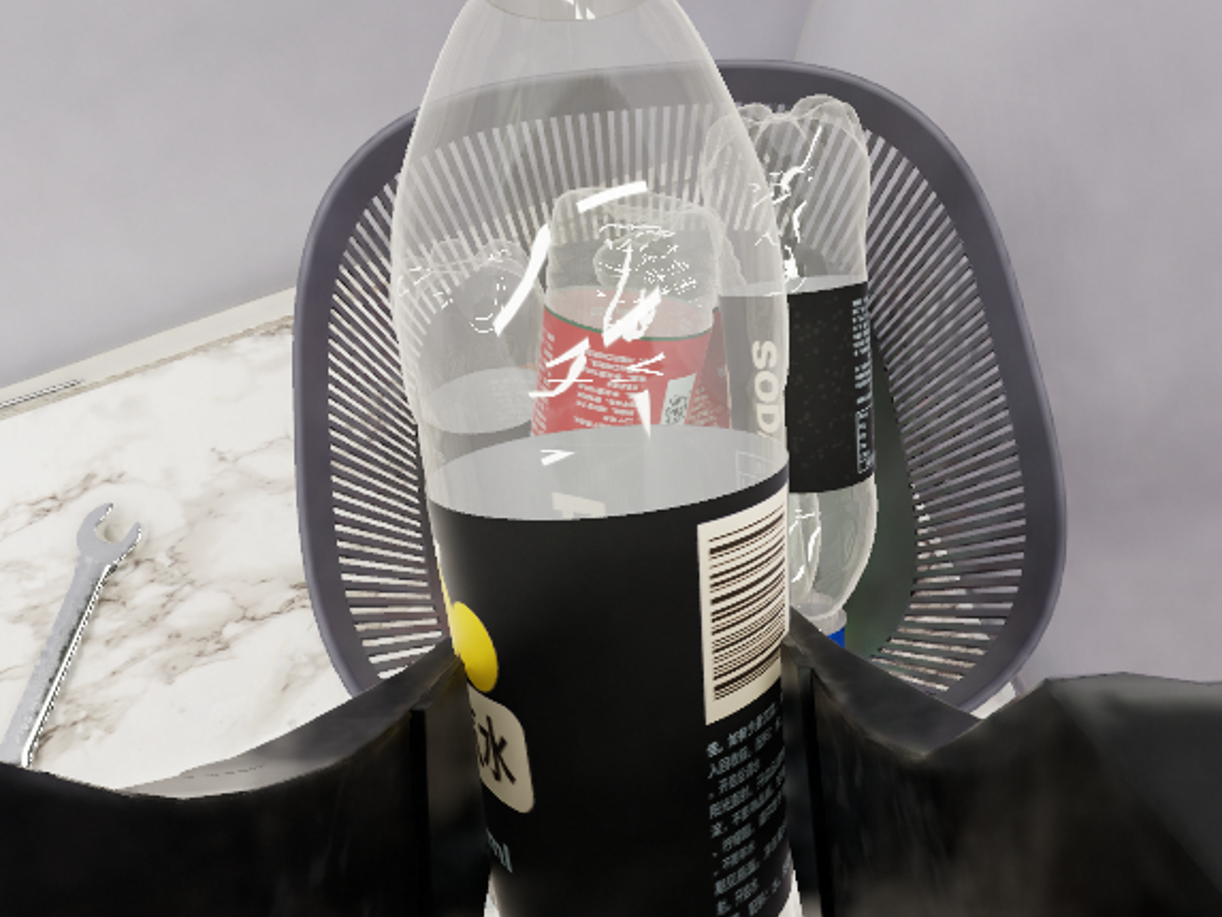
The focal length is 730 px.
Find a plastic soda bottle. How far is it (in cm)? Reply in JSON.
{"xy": [617, 877], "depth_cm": 10.9}
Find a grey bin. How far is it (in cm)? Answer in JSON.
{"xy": [777, 86], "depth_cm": 27.9}
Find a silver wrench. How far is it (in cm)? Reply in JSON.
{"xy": [37, 702], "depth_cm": 48.2}
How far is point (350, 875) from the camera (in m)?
0.078
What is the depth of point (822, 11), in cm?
48.6
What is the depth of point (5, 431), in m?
0.530
